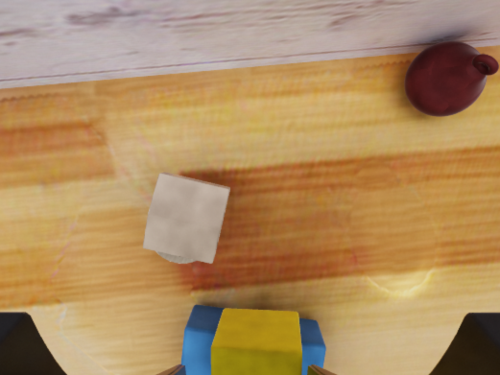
- Looking at the picture, what's the actual width of the dark red rounded bulb near (450, 82) in m? Reply in plain English.
- Close to 0.031 meters.
- Could you tell me the width of the beige block near (195, 209) in m? Reply in plain English.
- Probably around 0.029 meters.
- Along the viewing direction, how far away is the beige block near (195, 209) in m? Reply in plain English.
- The depth is 0.147 meters.
